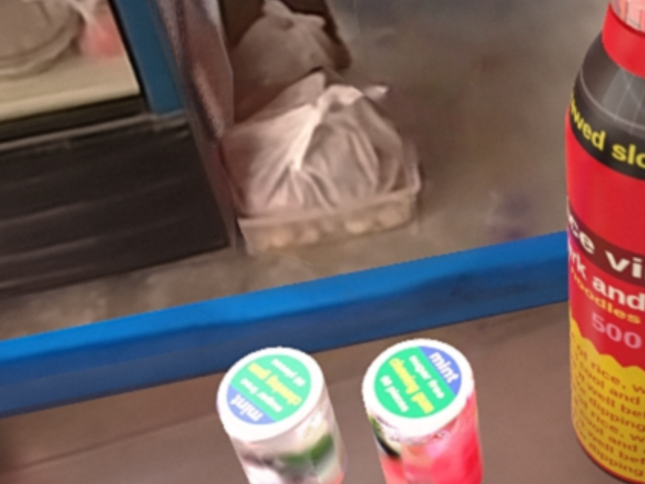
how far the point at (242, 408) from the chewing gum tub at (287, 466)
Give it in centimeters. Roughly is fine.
4 cm
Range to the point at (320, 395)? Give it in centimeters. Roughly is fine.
48 cm
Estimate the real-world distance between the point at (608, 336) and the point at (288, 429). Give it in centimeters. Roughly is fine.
15 cm
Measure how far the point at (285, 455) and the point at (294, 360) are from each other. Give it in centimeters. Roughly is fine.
4 cm
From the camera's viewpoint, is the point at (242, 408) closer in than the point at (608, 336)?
no
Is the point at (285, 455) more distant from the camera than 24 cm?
yes
